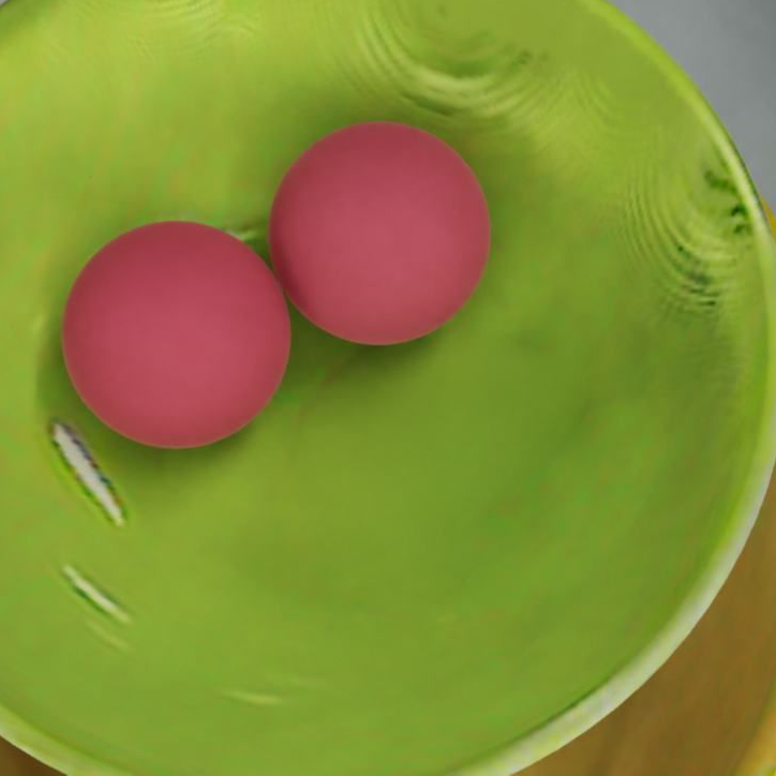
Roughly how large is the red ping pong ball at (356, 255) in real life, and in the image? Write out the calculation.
Real size ≈ 3.8 cm
Edges: (300, 311), (458, 154)
Size in pixels = √((458 − 300)² + (311 − 154)²) = 223 px
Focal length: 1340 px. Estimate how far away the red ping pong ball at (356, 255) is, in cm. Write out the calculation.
Depth = focal length × real size ÷ size in pixels = 1340 × 3.8 ÷ 223 = 22.8 cm
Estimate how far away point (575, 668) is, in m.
0.200
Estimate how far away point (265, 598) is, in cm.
23.4
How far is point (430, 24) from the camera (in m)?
0.245
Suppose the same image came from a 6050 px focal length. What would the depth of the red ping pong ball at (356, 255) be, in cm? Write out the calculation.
Depth = focal length × real size ÷ size in pixels = 6050 × 3.8 ÷ 223 = 103.1 cm
